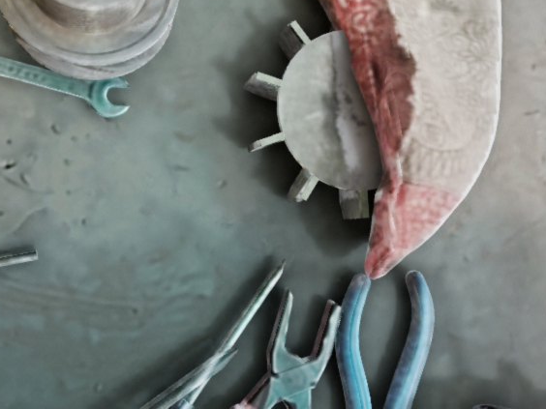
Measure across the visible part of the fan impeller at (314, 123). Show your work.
Actual size ≈ 6.7 cm
Endpoints: (253, 142), (366, 108)
Size in the image = √((366 − 253)² + (142 − 108)²) = 118 px
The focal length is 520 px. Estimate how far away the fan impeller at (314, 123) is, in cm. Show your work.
Depth = focal length × actual size ÷ size in the image = 520 × 6.7 ÷ 118 = 29.5 cm
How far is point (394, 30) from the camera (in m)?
0.28
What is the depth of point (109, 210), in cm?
28.3
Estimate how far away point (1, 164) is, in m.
0.28
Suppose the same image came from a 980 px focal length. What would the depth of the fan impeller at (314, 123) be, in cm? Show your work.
Depth = focal length × actual size ÷ size in the image = 980 × 6.7 ÷ 118 = 55.6 cm
